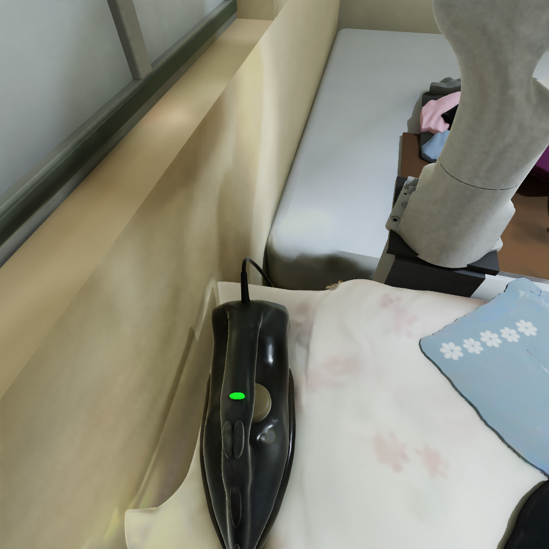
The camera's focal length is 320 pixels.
The front-to-back separation from the black iron at pixel (240, 474) back to the garment at pixel (433, 116) is 856 mm.
Comparing the spot at (461, 129) and the spot at (37, 139), the more distant object is the spot at (461, 129).
In the depth comparison of the spot at (490, 69) and the spot at (143, 47), the closer one is the spot at (490, 69).
The camera depth at the spot at (528, 240) is 872 mm.
The distance separating the black iron at pixel (240, 474) and the garment at pixel (433, 116) is roughly 1285 mm.
From the viewpoint of this photo, the spot at (156, 41) is 428 mm away.
